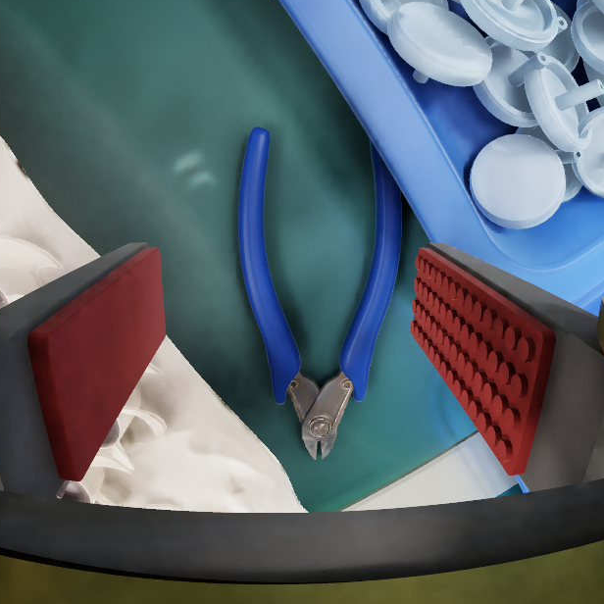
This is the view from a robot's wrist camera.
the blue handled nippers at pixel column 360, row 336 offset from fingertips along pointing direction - 4.2 centimetres
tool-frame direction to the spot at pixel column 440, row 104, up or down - up
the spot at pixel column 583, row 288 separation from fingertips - 9.7 centimetres
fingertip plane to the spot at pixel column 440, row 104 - 4.9 centimetres
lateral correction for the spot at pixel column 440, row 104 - right
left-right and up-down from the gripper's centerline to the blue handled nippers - 2.5 centimetres to the right / 2.9 centimetres down
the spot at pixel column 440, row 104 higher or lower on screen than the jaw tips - higher
